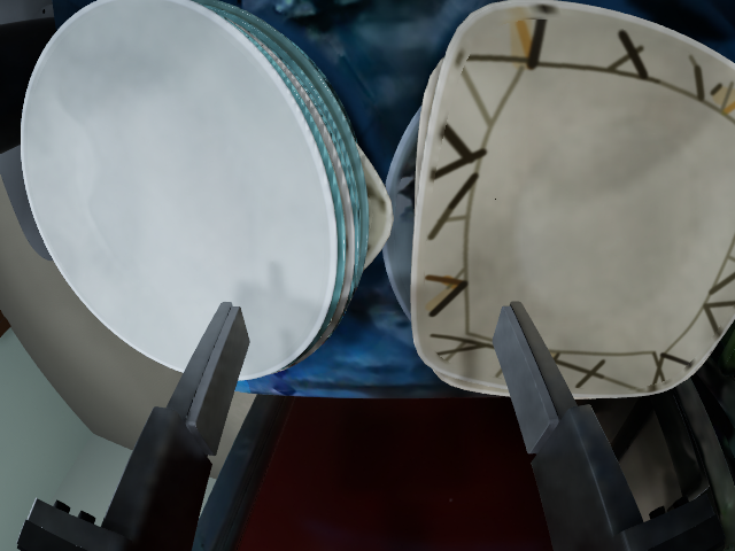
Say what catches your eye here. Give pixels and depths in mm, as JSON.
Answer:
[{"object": "plain white round plate", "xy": [216, 167], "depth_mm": 150}]

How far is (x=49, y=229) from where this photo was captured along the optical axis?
18.5 centimetres

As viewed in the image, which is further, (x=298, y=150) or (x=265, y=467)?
(x=265, y=467)

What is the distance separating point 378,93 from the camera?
17.8cm

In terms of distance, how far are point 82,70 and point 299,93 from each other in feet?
0.423

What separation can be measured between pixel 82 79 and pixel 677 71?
287 mm

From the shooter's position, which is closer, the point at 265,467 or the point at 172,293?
the point at 172,293

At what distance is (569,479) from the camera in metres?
0.070

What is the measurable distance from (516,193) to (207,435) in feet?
0.545

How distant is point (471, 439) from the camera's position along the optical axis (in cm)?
49.8

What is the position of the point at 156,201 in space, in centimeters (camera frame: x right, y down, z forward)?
(-11.1, -3.9, 16.8)

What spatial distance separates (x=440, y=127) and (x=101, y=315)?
254 millimetres

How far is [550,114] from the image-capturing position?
0.458 feet

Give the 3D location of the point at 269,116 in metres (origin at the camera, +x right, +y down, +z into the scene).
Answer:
(-0.036, -0.058, 0.122)

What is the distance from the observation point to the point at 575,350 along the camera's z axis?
20.5 centimetres

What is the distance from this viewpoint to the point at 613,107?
0.425 ft

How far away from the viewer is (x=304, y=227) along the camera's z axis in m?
0.146
